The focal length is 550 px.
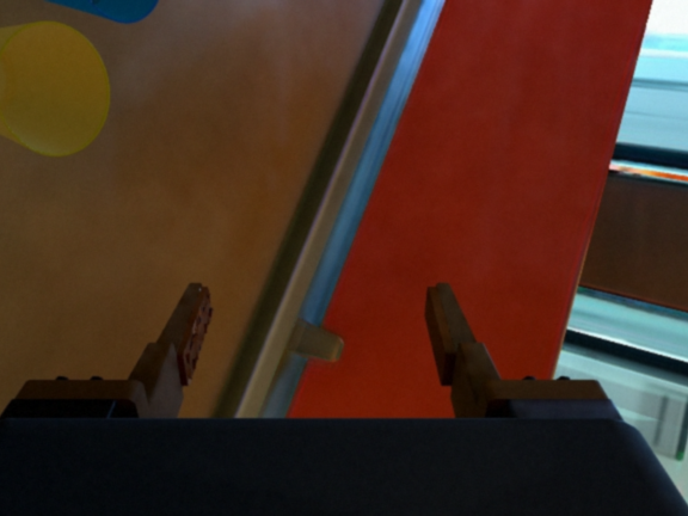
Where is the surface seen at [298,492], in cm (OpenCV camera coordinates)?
(-0.8, 4.1, 9.6)

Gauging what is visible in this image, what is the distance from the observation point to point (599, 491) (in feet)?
0.317

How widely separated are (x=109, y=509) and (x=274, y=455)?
29 millimetres

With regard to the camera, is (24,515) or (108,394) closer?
(24,515)

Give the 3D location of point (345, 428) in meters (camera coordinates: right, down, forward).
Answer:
(0.000, 0.034, 0.109)

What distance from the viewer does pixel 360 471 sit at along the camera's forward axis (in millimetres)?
100

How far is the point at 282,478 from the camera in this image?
0.098 metres

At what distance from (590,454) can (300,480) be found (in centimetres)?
5.4

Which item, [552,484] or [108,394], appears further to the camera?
[108,394]

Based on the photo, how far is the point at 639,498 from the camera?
0.314 ft

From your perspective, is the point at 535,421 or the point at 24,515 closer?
the point at 24,515

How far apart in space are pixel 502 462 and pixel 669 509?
0.090 ft

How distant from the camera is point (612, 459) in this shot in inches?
4.05

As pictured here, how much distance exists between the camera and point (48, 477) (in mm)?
98

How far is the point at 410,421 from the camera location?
0.110 metres

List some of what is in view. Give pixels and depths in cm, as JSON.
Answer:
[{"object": "yellow plastic cup", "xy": [17, 103], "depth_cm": 38.7}]

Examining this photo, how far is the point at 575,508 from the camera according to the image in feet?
0.308

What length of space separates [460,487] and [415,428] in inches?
0.60
